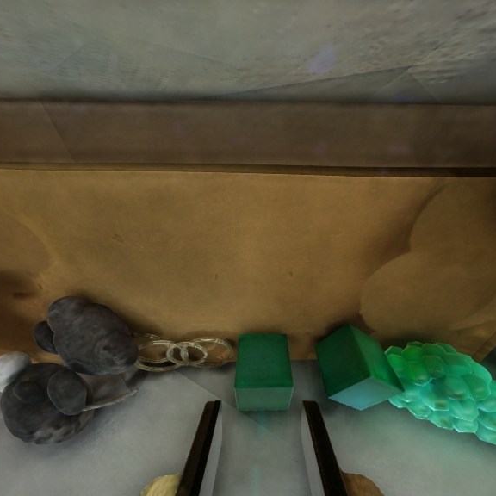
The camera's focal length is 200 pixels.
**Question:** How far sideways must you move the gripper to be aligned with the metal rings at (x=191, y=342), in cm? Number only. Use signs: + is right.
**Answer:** -4.3

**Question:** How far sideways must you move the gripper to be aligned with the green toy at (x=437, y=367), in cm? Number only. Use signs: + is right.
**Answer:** +9.0

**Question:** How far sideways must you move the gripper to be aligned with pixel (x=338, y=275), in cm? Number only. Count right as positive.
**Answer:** +3.8

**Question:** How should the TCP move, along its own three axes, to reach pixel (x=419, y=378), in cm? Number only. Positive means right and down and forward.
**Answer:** [+8.1, -1.1, +0.8]

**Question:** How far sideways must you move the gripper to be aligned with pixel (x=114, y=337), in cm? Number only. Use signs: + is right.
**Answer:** -7.3

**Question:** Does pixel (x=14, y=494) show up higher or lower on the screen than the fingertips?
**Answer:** lower

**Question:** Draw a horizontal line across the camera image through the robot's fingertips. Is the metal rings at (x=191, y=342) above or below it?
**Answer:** above

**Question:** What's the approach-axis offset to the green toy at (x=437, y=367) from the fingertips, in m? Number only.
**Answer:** 0.008

